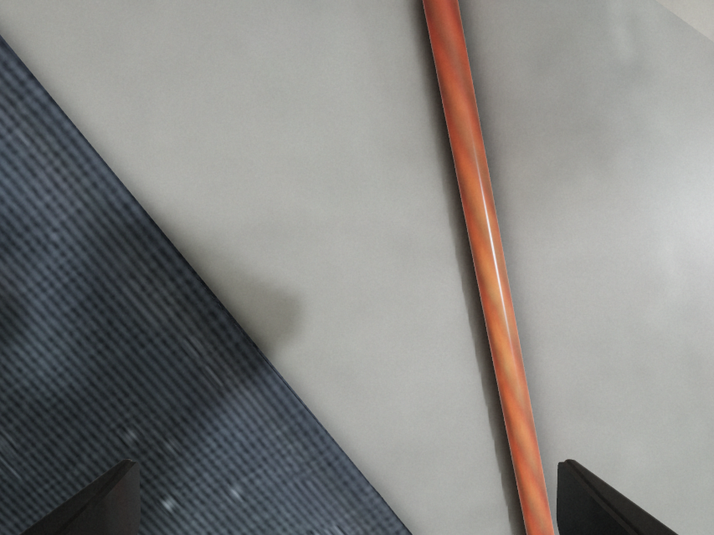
line length the red straw at (485, 264) to the surface at (443, 352) - 3.1 cm
the red straw at (485, 264) z-depth - 15.1 cm
the surface at (613, 36) distance from lens - 14.5 cm
camera range to the surface at (434, 280) - 16.1 cm
camera-to-surface at (485, 269) distance - 15.2 cm
